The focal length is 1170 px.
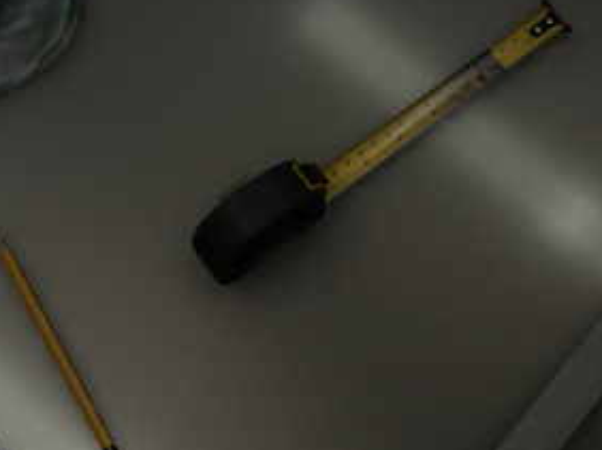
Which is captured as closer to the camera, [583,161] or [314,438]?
[314,438]

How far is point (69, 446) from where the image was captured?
2.126 feet

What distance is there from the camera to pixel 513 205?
0.686 meters

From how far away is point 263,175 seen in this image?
0.620 metres

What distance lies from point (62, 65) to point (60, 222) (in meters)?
0.098

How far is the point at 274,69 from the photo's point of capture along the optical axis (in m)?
0.706

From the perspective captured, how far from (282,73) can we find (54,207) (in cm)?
15.6

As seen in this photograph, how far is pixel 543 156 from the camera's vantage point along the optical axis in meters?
0.694

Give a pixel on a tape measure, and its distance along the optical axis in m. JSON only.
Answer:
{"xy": [289, 190], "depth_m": 0.620}

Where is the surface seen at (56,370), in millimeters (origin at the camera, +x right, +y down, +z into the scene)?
(-135, 80, 658)

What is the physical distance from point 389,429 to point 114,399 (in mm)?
153

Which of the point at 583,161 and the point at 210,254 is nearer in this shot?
the point at 210,254

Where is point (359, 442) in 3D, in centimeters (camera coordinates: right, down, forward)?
(3.3, 12.1, 65.0)

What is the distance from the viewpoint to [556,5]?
71.9 cm

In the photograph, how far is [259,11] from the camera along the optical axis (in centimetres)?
71.5

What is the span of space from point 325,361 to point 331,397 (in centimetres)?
2.1

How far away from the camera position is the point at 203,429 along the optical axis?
2.135 ft
